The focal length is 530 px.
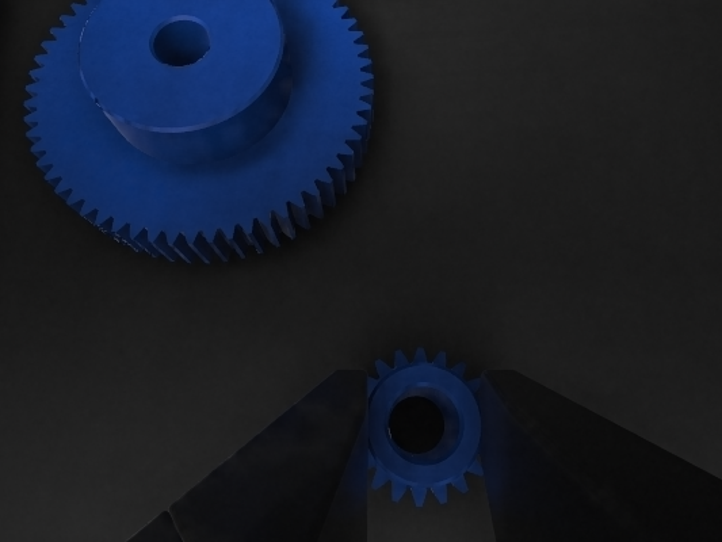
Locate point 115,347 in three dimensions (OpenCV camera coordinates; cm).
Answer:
(-4.2, 1.3, 9.3)

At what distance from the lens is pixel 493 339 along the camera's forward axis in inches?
3.62

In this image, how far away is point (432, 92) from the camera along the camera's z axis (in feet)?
0.351

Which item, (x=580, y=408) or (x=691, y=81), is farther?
(x=691, y=81)

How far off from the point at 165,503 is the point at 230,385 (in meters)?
0.020

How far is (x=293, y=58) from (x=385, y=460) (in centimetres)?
7.2

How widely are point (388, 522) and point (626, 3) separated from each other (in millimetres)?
114

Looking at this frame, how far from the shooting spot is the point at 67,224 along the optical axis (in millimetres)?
100

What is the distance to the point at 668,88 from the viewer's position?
0.349ft

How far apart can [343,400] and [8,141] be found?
92mm

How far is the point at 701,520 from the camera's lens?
0.033m

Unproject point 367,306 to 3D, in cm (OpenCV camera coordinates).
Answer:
(0.1, 0.6, 9.4)

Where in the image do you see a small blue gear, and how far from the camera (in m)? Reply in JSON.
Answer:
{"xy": [457, 416], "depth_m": 0.070}

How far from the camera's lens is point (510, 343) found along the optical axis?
0.301 ft

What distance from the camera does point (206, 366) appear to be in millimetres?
91

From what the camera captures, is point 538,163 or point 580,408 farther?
point 538,163

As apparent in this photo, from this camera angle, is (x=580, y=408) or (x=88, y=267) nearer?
(x=580, y=408)

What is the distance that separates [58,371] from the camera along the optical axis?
91 mm

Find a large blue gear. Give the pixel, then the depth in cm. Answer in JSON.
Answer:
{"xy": [117, 114], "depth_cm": 8.3}
